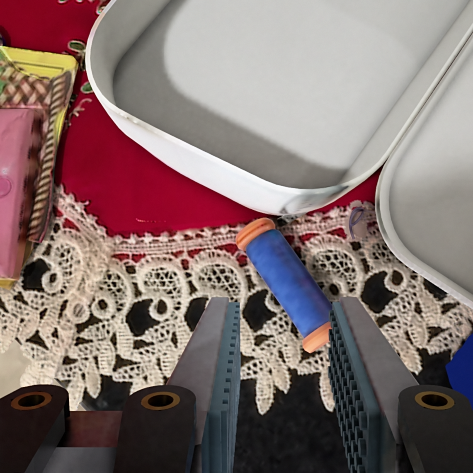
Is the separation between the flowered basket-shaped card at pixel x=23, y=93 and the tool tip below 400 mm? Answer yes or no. Yes.
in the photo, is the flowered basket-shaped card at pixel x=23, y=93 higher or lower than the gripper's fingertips Higher.
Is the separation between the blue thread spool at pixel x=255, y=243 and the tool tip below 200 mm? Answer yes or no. Yes.
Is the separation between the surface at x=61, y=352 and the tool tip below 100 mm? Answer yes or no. No.
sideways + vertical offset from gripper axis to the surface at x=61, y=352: Left 97 mm, down 49 mm.
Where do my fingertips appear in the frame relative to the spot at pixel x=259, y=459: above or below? Above.
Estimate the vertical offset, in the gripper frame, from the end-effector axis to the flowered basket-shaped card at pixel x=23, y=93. Up 66 mm.
